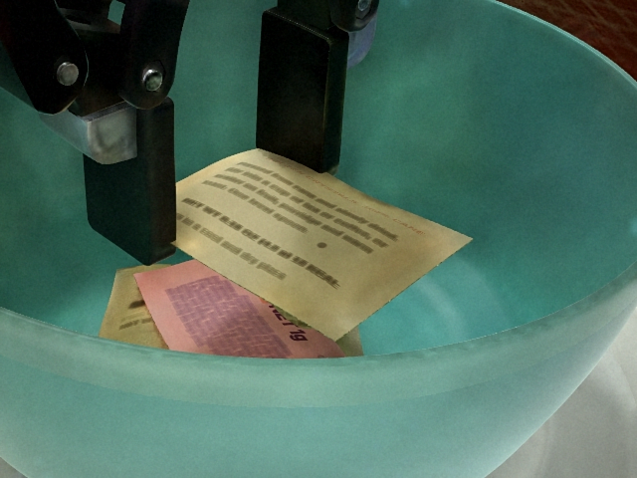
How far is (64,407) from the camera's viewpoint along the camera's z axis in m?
0.162

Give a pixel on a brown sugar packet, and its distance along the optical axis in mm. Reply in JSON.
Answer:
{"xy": [342, 273], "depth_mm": 210}

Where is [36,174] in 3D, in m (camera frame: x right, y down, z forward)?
(-0.073, -0.017, 0.277)

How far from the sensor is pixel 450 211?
0.289 metres

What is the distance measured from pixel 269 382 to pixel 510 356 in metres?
0.037

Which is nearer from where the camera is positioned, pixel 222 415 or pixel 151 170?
pixel 222 415

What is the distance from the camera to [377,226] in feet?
0.733

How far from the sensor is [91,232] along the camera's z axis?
0.927 feet

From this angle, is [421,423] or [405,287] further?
[405,287]

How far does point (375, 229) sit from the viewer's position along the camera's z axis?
22.2cm

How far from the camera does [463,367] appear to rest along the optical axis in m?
0.158

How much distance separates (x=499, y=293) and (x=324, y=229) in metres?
0.066

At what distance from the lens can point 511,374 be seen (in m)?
0.165

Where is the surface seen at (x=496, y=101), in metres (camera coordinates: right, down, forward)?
(0.046, -0.036, 0.278)

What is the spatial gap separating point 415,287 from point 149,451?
4.98 inches

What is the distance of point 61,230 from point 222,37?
7.0cm

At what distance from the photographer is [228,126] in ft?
0.996

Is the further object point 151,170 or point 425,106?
point 425,106
